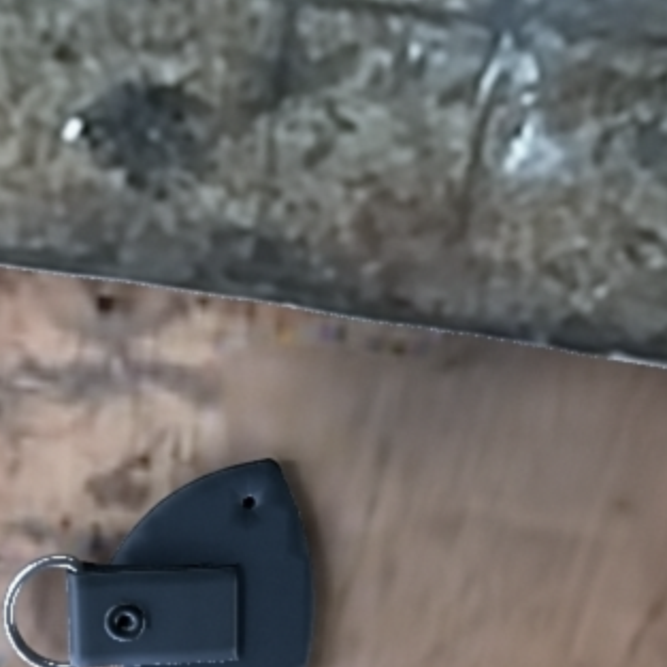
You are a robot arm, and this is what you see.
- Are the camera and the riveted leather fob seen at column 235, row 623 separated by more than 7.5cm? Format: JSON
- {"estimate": true}
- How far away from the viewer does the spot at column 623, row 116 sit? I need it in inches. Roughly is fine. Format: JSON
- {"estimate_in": 6}
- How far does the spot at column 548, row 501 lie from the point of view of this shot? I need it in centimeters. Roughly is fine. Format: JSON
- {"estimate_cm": 18}
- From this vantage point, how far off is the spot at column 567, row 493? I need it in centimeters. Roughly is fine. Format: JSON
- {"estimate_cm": 18}
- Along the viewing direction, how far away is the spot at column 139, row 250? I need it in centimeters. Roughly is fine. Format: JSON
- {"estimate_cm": 15}
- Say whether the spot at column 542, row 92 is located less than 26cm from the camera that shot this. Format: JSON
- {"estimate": true}
